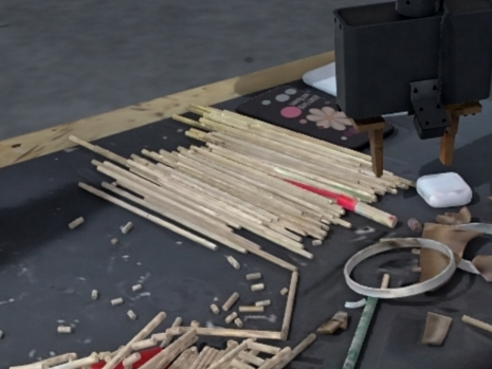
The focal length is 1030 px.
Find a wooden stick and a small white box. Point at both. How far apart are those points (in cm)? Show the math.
Wooden stick: at (322, 210), depth ~ 97.0 cm
Small white box: at (449, 191), depth ~ 99.2 cm
Gap in the image plane ~ 12.3 cm
Depth gap = 99.2 - 97.0 = 2.2 cm
Distance = sqrt(gap in the image plane**2 + depth gap**2) = sqrt(12.3**2 + 2.2**2) = 12.5 cm
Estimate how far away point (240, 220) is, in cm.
96.8
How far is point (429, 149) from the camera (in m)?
1.10
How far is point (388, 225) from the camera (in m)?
0.96
